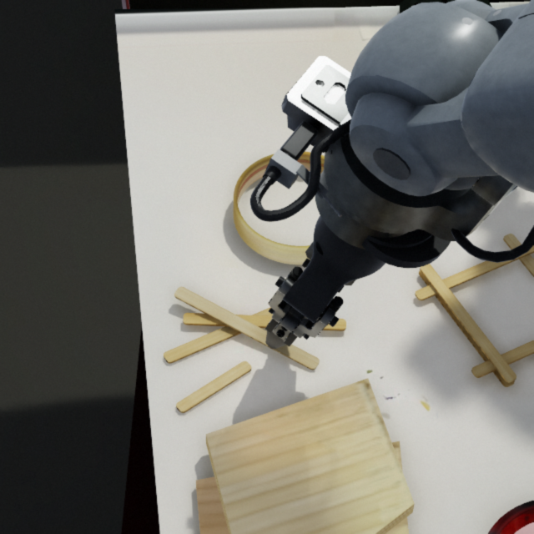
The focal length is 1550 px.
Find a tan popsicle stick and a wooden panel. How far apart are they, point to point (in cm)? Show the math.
Tan popsicle stick: at (257, 336), depth ~ 106.5 cm
Wooden panel: at (269, 486), depth ~ 97.6 cm
Offset in the image plane ~ 9.1 cm
Depth offset = 106.5 - 97.6 = 8.9 cm
Straight-line distance = sqrt(offset in the image plane**2 + depth offset**2) = sqrt(9.1**2 + 8.9**2) = 12.7 cm
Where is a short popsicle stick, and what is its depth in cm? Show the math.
Location: (219, 382)
Edges: (178, 409), (249, 364)
Apparent size = sqrt((249 - 178)**2 + (409 - 364)**2) = 84 px
Physical size ~ 6.0 cm
Distance from the camera = focal length * physical size / apparent size = 1550 * 6.0 / 84 = 110.7 cm
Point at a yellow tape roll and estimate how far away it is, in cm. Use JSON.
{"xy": [255, 240], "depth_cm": 111.0}
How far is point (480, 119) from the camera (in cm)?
70.5
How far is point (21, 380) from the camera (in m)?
1.891
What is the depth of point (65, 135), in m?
2.149
